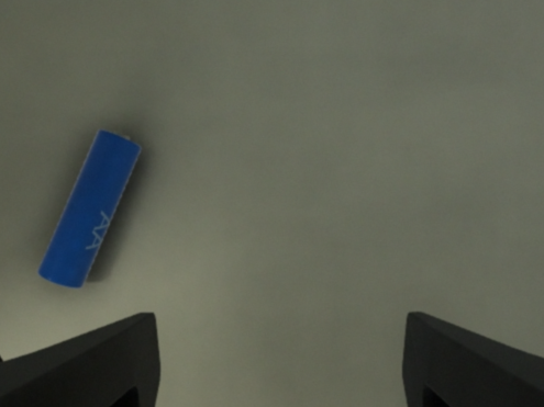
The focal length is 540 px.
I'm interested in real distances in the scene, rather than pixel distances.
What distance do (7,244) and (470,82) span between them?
0.161m

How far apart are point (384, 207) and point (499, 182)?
0.037 metres

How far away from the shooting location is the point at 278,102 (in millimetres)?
179

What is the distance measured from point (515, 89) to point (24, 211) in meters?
0.165

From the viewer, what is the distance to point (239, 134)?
0.586 ft

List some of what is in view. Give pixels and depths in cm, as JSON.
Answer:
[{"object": "blue battery", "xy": [99, 192], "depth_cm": 16.6}]

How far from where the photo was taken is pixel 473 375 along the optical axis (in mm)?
66

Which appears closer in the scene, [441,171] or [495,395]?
[495,395]

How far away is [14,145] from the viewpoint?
0.185 metres

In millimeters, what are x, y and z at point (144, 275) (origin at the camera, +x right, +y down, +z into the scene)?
(-41, 24, 176)

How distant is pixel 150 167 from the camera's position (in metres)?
0.180

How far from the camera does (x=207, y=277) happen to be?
175 mm

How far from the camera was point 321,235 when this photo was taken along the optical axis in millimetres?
173

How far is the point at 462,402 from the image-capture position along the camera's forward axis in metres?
0.070

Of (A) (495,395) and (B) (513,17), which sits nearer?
(A) (495,395)

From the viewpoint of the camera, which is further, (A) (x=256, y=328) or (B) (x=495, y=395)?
(A) (x=256, y=328)

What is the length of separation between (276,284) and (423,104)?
0.075 metres

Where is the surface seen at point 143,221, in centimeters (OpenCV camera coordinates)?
(-4.2, 0.6, 17.8)
